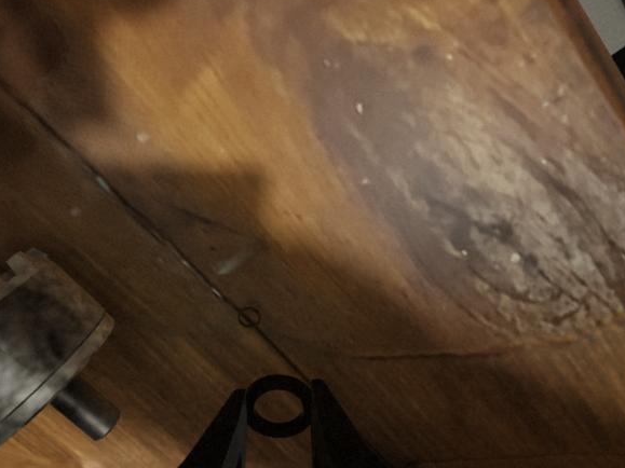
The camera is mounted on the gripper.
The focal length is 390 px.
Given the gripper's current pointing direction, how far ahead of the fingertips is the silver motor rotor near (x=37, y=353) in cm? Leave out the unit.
1.0
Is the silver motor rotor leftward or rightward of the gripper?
left
